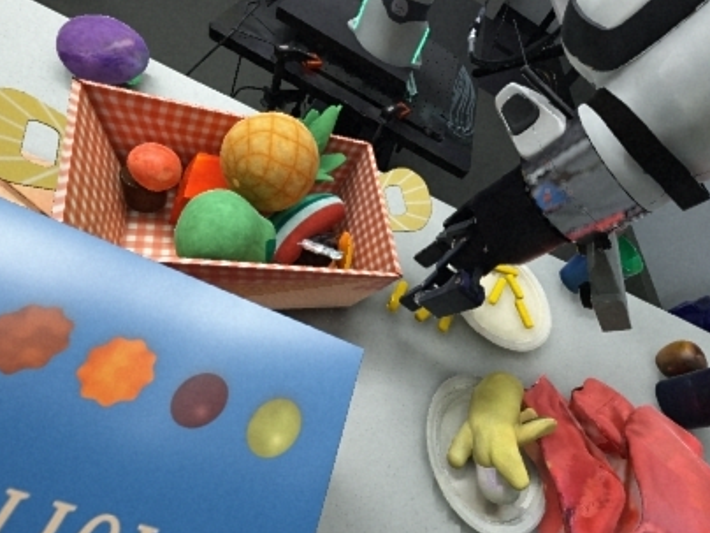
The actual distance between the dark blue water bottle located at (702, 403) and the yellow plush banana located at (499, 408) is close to 35 cm.
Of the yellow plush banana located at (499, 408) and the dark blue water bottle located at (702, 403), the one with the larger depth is the dark blue water bottle.
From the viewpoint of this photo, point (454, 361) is 42 cm away.
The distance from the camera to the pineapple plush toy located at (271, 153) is 30 cm.
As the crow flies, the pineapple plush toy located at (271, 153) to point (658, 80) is 26 cm.
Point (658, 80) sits 18 cm from the camera.
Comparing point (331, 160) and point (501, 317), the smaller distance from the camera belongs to point (331, 160).
